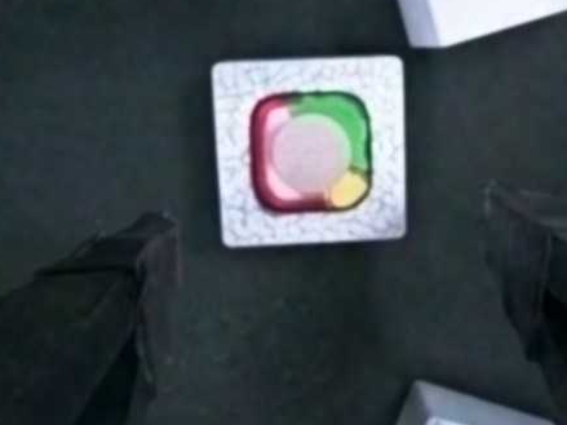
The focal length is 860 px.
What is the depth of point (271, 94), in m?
0.167
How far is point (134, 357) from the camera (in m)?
0.123
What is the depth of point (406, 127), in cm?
19.2
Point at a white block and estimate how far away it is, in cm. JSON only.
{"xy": [306, 163], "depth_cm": 16.9}
